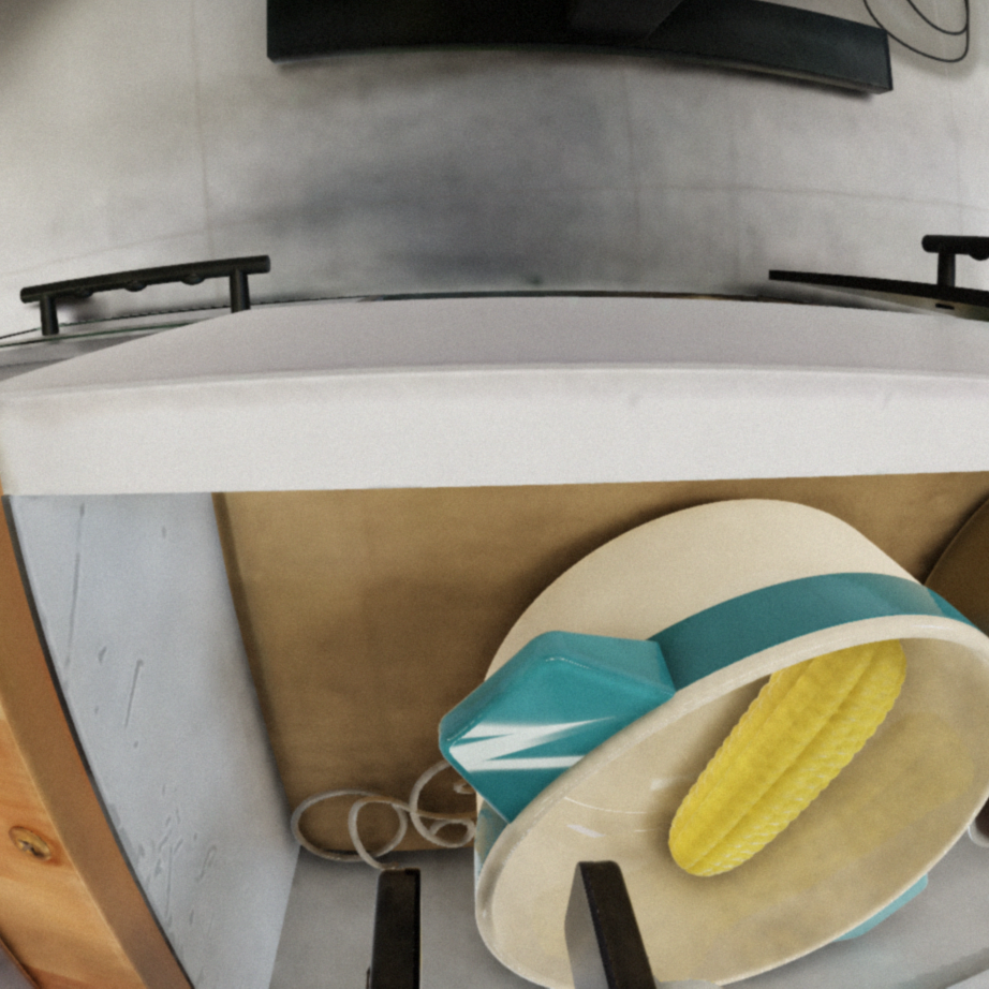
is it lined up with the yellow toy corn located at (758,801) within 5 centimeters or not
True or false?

false

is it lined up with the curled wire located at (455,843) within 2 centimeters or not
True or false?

false

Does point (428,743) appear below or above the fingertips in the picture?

above

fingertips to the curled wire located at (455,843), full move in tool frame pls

left: 0.4 centimeters, down: 5.8 centimeters, forward: 6.7 centimeters

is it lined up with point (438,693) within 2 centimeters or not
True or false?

true

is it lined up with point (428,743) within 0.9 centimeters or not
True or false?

false

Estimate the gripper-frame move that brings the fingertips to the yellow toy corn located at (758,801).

right: 7.2 centimeters, down: 2.0 centimeters, forward: 3.6 centimeters

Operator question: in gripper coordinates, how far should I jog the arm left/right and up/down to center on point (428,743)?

left: 1.2 centimeters, down: 1.8 centimeters

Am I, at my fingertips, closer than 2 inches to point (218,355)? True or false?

false

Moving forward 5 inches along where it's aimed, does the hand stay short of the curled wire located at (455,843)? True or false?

false

